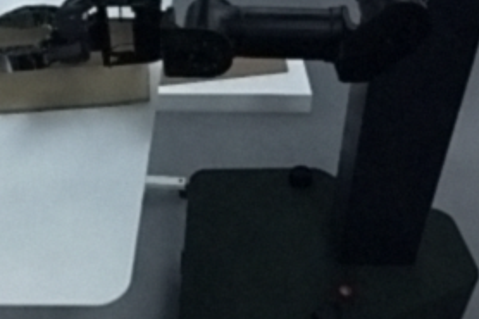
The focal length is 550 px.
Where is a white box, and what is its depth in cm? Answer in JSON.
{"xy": [266, 93], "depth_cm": 237.7}
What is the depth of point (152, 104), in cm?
103.0
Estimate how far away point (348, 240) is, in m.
1.255
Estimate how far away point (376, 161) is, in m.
1.120
